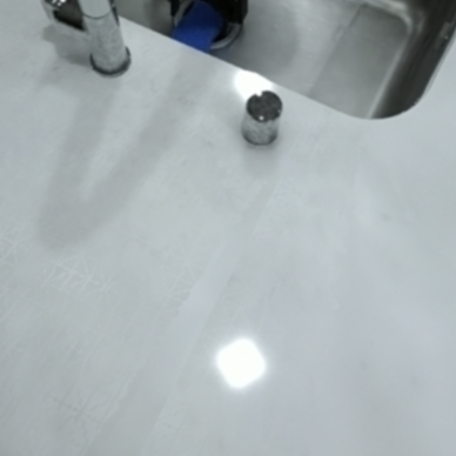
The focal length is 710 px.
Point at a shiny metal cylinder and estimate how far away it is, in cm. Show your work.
Pixel: (262, 104)
Edges: (243, 114), (280, 121)
Size in the image = sqrt((280 - 243)**2 + (121 - 114)**2) = 38 px
True size ~ 4.3 cm
Depth = focal length * true size / size in the image = 710 * 4.3 / 38 = 80.3 cm
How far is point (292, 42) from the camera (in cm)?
118.2
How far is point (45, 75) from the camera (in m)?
0.875
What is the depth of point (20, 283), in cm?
78.8
